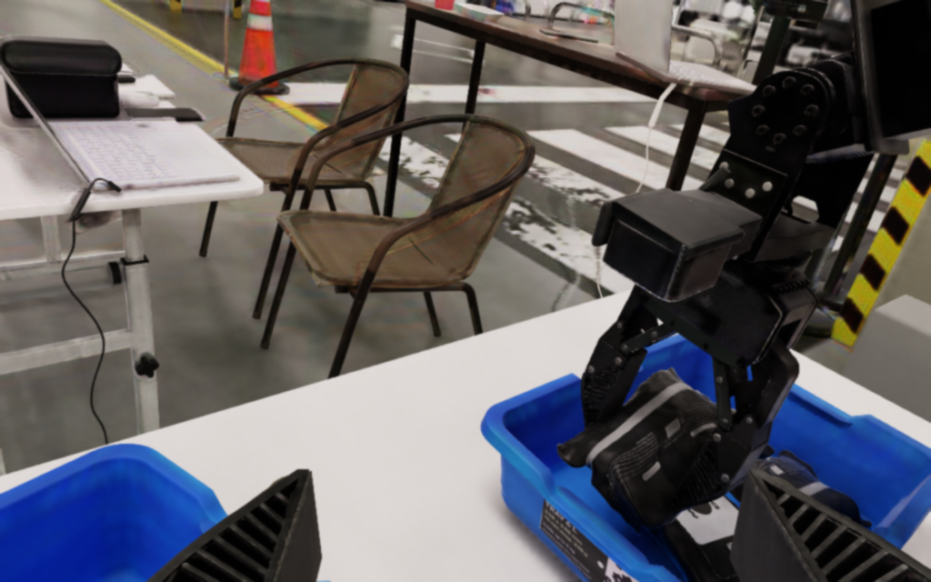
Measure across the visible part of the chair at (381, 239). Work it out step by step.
True size ≈ 53.0 cm
Opposite edges: (285, 211), (475, 267)
Size in the image = √((475 − 285)² + (267 − 211)²) = 198 px
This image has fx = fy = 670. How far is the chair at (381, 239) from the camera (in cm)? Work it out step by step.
Depth = focal length × true size ÷ size in the image = 670 × 53.0 ÷ 198 = 179.3 cm
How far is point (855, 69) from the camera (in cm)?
31.0
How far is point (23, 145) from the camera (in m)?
1.160
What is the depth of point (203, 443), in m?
0.521
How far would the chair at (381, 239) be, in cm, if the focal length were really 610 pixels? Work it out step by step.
Depth = focal length × true size ÷ size in the image = 610 × 53.0 ÷ 198 = 163.3 cm
